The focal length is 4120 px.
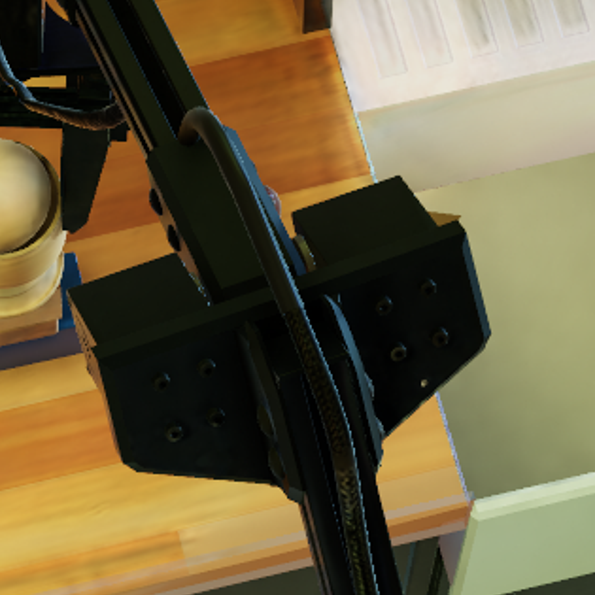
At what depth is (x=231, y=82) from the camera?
1577 millimetres

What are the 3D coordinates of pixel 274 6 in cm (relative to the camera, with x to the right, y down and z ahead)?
(-0.9, -11.2, 159.0)

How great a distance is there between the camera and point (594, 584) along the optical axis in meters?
1.713

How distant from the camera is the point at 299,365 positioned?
1.098 metres

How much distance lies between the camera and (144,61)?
1.211 m

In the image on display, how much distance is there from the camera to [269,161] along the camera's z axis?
1.566 meters

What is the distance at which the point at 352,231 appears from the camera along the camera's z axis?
1141 millimetres

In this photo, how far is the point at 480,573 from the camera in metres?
1.580

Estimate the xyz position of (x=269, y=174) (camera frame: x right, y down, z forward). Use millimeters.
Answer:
(-11, -46, 1564)

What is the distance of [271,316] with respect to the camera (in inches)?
43.74

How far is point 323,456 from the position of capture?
111.9 centimetres
